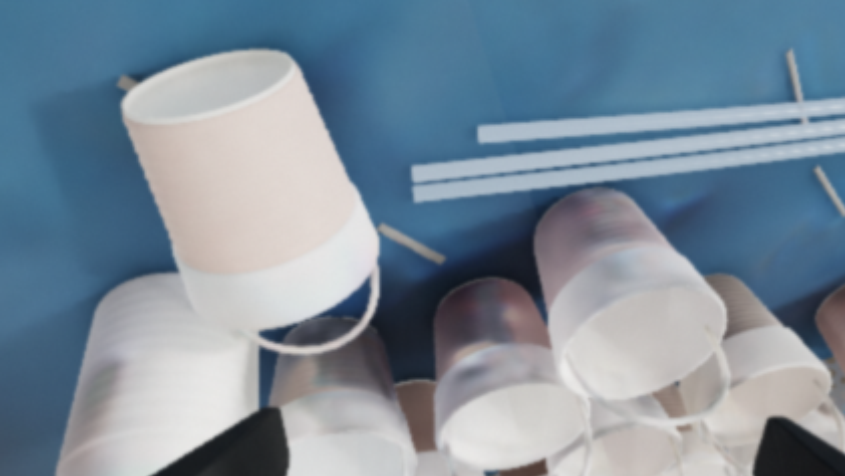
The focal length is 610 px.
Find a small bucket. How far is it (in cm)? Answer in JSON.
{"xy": [651, 332], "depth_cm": 29.7}
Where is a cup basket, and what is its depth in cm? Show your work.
Pixel: (237, 207)
Edges: (171, 239), (345, 172)
Size in the image = √((345 - 171)² + (239 - 172)²) = 186 px
Real size ≈ 6.2 cm
Distance = focal length × real size / size in the image = 610 × 6.2 / 186 = 20.3 cm
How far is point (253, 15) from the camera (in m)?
0.21
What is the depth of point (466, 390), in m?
0.27
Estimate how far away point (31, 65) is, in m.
0.21
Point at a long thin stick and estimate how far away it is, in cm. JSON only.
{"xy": [585, 127], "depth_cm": 26.1}
